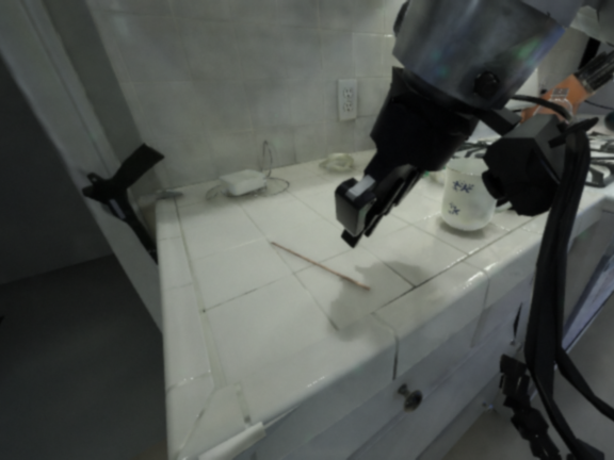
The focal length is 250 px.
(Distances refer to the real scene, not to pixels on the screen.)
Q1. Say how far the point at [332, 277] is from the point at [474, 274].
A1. approx 0.182 m

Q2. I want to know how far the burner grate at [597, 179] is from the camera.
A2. 0.480 m.

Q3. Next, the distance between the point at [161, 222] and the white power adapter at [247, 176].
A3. Approximately 0.190 m.

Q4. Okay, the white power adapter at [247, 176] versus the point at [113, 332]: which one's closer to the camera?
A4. The closer one is the white power adapter at [247, 176].

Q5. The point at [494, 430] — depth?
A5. Approximately 0.845 m.

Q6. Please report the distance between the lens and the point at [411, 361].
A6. It's about 0.257 m away.

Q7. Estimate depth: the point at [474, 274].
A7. Somewhere near 0.294 m.

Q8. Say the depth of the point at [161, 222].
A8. Roughly 0.511 m.

